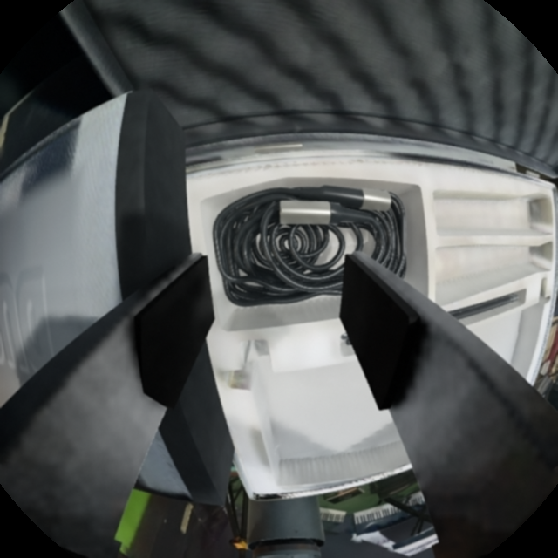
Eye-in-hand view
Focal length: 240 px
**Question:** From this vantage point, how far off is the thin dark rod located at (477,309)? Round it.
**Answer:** 20 cm.

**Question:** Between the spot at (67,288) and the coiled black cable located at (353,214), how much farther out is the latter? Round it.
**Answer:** 11 cm.

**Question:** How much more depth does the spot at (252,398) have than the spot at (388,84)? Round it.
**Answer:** 9 cm.

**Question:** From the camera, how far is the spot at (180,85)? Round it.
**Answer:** 10 cm.

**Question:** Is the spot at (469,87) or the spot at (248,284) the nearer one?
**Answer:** The spot at (469,87).

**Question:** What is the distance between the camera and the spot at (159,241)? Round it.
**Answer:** 7 cm.

